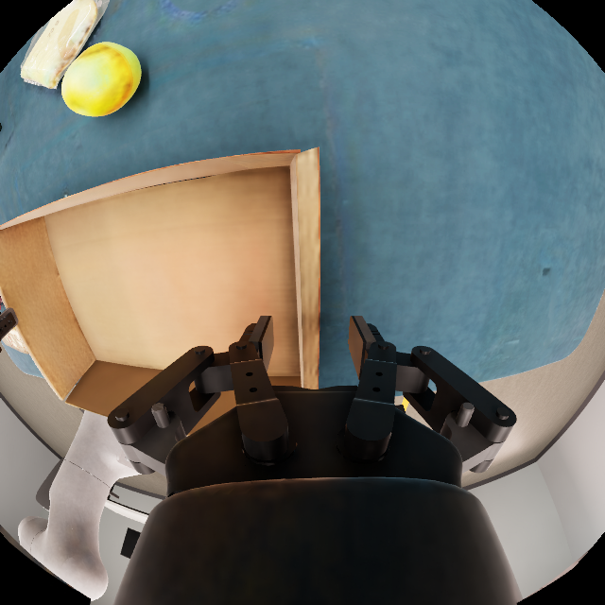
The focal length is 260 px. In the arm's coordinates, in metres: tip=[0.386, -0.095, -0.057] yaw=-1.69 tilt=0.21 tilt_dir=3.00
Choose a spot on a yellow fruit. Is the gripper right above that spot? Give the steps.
Yellow fruit: at (117, 83)
Spot straight below the gripper: (311, 323)
Offset right in the picture: about -0.153 m
Offset up in the picture: about 0.185 m
Picture right, in the arm's axes = (cos(yaw), sin(yaw)) = (cos(-1.69), sin(-1.69)) = (-0.119, -0.993)
Picture up, in the arm's axes = (-sin(yaw), cos(yaw)) = (0.993, -0.119)
Move = offset right * picture right + offset up * picture up = -0.153 * (-0.119, -0.993) + 0.185 * (0.993, -0.119) = (0.202, 0.130) m
Target = tip + move = (0.386, -0.095) + (0.202, 0.130) = (0.588, 0.035) m
Length of the move = sqrt(0.202^2 + 0.130^2) = 0.240 m
Lined up (within 0.02 m)? 0.240 >= 0.02, so no
